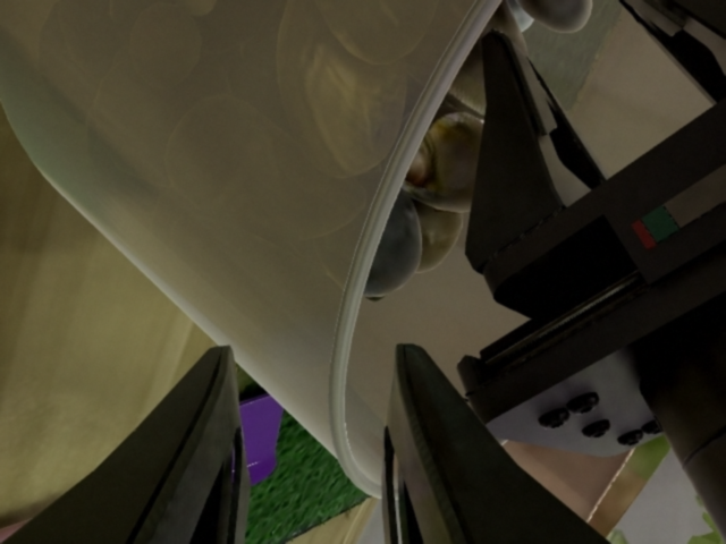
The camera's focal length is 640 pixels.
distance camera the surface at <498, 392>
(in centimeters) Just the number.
11.0
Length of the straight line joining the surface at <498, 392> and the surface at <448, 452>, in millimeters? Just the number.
45
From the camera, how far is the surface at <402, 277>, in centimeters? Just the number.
20.0
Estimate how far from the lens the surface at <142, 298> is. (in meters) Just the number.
0.276
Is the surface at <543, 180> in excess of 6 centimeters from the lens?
yes
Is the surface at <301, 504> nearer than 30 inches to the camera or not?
yes
